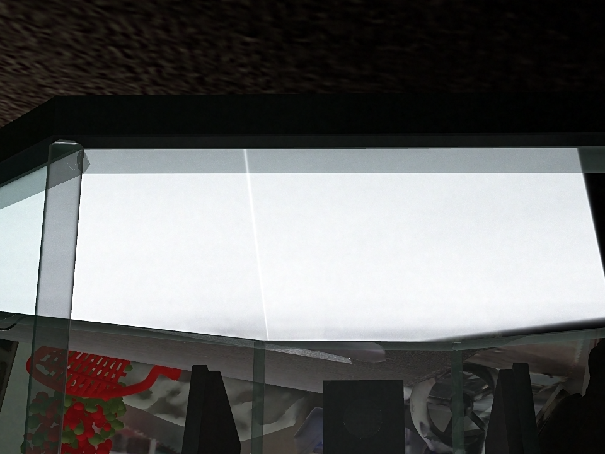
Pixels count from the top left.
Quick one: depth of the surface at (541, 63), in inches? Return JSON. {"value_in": 5.1}
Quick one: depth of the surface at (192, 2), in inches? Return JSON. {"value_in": 5.1}
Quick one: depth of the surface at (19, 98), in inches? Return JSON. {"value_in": 7.5}
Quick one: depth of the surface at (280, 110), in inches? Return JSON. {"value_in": 2.9}
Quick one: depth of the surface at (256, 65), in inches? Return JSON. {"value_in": 5.9}
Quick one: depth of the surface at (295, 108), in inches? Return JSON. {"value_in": 2.9}
